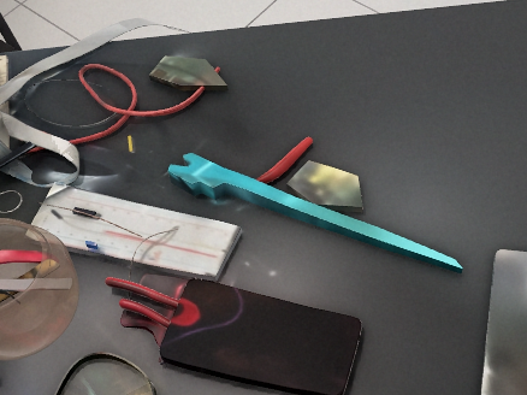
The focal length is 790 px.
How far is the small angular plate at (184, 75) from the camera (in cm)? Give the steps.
True span ~ 6.8 cm
Opposite edges: (149, 73), (217, 73)
Span in the image = 217 - 149 = 68 px
Distance = focal length * true span / span in the image = 790 * 6.8 / 68 = 79.0 cm
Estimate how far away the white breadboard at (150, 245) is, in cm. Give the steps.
True span ~ 17.6 cm
Opposite edges: (34, 218), (226, 263)
Span in the image = sqrt((226 - 34)**2 + (263 - 218)**2) = 197 px
Distance = focal length * true span / span in the image = 790 * 17.6 / 197 = 70.6 cm
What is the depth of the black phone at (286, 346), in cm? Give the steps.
True span ~ 14.6 cm
Opposite edges: (172, 318), (352, 363)
Span in the image = sqrt((352 - 172)**2 + (363 - 318)**2) = 186 px
Distance = focal length * true span / span in the image = 790 * 14.6 / 186 = 62.0 cm
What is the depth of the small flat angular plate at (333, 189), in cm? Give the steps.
True span ~ 6.5 cm
Opposite edges: (293, 176), (362, 198)
Span in the image = sqrt((362 - 293)**2 + (198 - 176)**2) = 72 px
Distance = focal length * true span / span in the image = 790 * 6.5 / 72 = 71.3 cm
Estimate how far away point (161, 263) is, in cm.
66.1
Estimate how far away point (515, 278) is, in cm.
65.0
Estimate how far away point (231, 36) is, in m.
0.820
